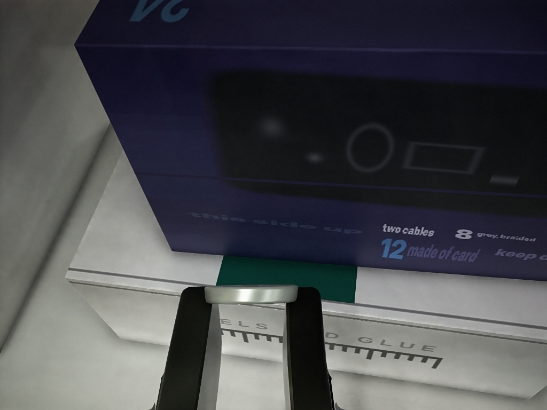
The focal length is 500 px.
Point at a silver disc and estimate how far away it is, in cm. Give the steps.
Pixel: (267, 296)
Opposite edges: (204, 294), (297, 294)
Apparent span = 297 - 204 = 93 px
Actual span ≈ 1.8 cm
Depth = focal length * actual span / apparent span = 500 * 1.8 / 93 = 9.7 cm
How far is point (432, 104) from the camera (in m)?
0.130
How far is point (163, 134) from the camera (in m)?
0.154
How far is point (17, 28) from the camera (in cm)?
26.6
